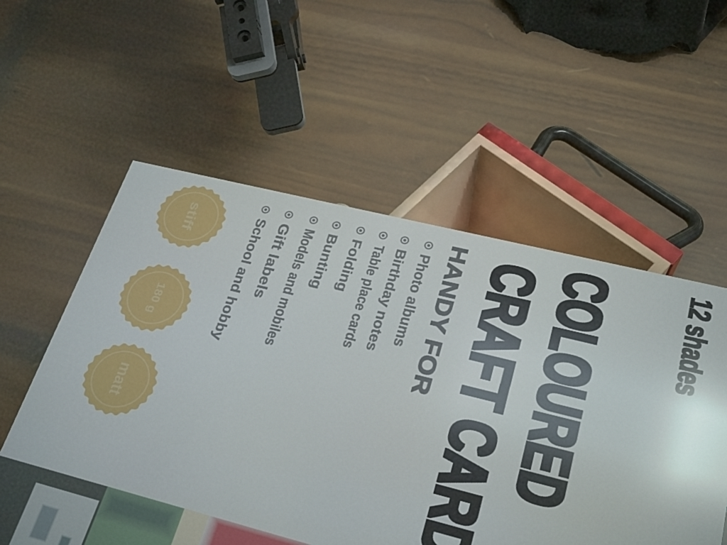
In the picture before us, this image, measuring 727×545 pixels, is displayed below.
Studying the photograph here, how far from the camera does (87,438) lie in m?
0.410

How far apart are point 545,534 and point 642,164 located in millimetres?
282

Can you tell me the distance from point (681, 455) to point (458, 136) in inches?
10.86

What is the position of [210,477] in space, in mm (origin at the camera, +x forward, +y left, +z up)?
(398, 60, -81)

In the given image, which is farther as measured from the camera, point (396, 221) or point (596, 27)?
point (596, 27)

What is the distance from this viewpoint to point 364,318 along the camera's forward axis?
1.388ft

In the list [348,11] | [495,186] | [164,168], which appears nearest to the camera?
[164,168]

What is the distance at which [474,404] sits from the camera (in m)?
0.403

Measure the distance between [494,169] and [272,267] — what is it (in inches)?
5.24

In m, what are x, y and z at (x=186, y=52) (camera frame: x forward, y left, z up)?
(0.654, 0.115, 0.142)

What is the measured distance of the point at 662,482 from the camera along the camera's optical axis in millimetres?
383

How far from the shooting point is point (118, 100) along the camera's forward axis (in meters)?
0.642

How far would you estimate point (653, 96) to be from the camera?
0.609m

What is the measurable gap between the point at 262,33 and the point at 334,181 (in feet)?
0.497

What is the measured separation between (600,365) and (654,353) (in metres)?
0.022

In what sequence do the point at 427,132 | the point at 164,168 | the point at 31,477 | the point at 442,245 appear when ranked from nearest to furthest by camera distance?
1. the point at 31,477
2. the point at 442,245
3. the point at 164,168
4. the point at 427,132

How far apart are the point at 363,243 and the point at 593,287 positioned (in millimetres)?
99

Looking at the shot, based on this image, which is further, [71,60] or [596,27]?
[71,60]

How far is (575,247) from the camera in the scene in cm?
49.9

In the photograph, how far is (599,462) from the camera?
1.273 ft

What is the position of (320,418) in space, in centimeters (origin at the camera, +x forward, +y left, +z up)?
(40.5, 1.7, -5.8)

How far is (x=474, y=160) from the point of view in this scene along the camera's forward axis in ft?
1.657

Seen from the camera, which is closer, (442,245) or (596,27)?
(442,245)
